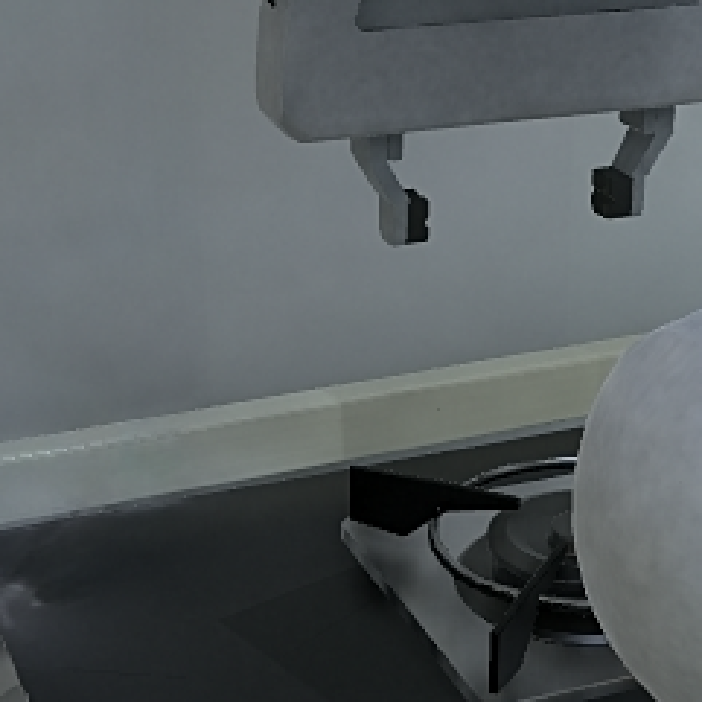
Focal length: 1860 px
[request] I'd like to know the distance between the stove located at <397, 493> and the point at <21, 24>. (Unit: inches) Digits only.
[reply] 13.4
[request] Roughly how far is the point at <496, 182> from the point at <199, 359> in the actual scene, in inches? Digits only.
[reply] 8.8
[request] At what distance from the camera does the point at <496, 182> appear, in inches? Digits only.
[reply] 47.7
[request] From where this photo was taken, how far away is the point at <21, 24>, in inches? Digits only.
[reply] 42.1
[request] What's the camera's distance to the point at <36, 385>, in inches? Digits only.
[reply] 45.3
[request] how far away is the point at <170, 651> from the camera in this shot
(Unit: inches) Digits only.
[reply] 38.8
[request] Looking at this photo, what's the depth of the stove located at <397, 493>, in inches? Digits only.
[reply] 42.3
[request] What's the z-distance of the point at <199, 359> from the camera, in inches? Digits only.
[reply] 46.5
